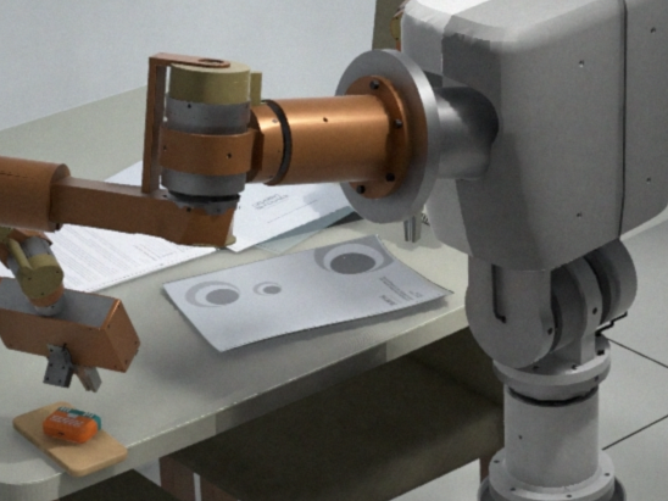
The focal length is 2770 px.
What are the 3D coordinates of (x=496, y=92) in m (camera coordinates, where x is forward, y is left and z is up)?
(2.629, -0.155, 0.151)

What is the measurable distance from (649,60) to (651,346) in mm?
2191

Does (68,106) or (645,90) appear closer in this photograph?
(645,90)

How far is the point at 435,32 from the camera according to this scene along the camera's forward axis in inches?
104.37

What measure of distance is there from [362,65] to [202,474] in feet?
3.932

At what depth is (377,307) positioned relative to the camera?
3419 mm

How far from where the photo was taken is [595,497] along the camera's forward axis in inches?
115.87

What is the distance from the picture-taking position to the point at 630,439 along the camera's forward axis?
4.608 meters

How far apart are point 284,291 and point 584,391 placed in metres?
0.663

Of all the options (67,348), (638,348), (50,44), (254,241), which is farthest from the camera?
(638,348)

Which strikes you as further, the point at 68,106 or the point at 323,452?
the point at 68,106

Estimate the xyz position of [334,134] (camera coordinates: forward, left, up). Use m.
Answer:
(2.570, -0.001, 0.108)

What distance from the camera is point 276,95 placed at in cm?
453.3

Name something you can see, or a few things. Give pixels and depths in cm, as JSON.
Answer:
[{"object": "phone", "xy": [79, 456], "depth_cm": 311.4}, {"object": "grey-white booklet", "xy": [377, 276], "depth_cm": 350.6}, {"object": "translucent plastic sheet", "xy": [283, 239], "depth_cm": 361.4}]

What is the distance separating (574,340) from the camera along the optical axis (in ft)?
9.432

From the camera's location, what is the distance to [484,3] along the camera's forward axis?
8.765 feet

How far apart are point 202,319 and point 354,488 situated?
35.8 centimetres

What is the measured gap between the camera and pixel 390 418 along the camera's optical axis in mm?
3741
